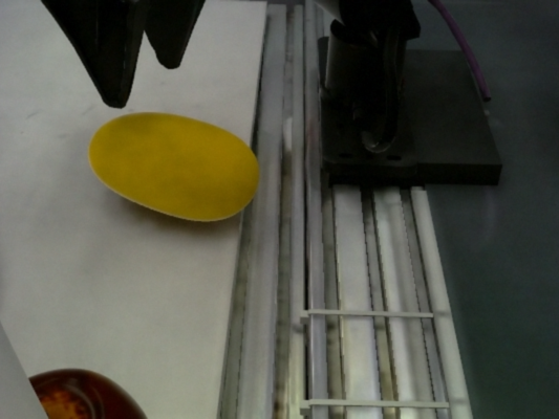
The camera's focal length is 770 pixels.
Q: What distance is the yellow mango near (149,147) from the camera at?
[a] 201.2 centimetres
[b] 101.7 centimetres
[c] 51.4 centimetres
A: c
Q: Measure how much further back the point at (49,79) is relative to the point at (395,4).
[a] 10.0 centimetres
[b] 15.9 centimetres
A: b
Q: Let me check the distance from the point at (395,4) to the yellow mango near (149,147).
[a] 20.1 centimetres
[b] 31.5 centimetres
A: a
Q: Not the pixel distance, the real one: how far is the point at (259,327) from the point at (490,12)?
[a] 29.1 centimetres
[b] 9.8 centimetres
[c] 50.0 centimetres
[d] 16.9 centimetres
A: c
